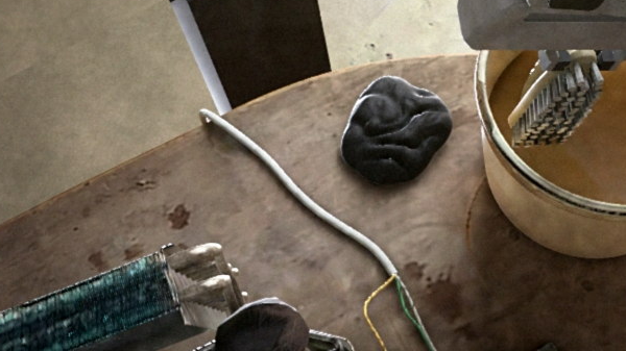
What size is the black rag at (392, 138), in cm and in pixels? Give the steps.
Physical size ≈ 9.8 cm
Opposite edges: (371, 182), (418, 88)
Size in pixels = √((418 − 371)² + (182 − 88)²) = 105 px
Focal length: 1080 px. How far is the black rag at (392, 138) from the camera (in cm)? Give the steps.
Depth = focal length × physical size / size in pixels = 1080 × 9.8 / 105 = 100.8 cm
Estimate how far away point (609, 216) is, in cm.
77.3
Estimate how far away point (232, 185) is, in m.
1.003
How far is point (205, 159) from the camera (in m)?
1.019
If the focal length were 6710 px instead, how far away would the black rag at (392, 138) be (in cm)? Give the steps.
Depth = focal length × physical size / size in pixels = 6710 × 9.8 / 105 = 626.3 cm
